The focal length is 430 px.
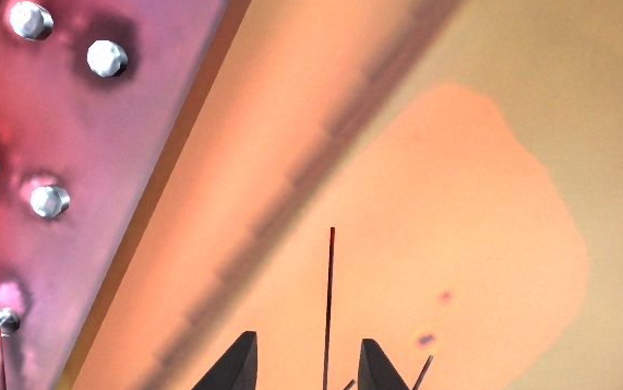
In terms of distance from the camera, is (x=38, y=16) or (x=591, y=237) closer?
(x=38, y=16)

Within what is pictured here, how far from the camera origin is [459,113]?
11.8cm

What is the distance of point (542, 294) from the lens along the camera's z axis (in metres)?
0.13

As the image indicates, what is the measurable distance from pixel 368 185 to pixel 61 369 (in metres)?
0.09

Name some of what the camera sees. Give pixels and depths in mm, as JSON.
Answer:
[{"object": "short dark wire", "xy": [326, 349], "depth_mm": 131}]

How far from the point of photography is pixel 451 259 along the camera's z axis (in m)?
0.13

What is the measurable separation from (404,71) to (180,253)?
83mm

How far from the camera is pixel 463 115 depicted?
0.12 m

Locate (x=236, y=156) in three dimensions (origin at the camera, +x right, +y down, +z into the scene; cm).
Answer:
(-2.1, -1.1, 12.2)

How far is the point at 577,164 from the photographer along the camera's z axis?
0.12m

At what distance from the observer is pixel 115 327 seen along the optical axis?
13.4cm

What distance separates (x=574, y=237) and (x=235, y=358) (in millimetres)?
99

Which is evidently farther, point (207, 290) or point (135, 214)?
point (207, 290)

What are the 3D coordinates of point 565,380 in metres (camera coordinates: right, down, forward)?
(0.077, 0.057, 0.131)

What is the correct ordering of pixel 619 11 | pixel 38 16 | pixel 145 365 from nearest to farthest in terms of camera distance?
1. pixel 38 16
2. pixel 619 11
3. pixel 145 365

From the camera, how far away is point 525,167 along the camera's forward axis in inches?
4.72

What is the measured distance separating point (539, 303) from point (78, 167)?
12.6 centimetres

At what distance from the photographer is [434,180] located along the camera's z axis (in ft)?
0.40
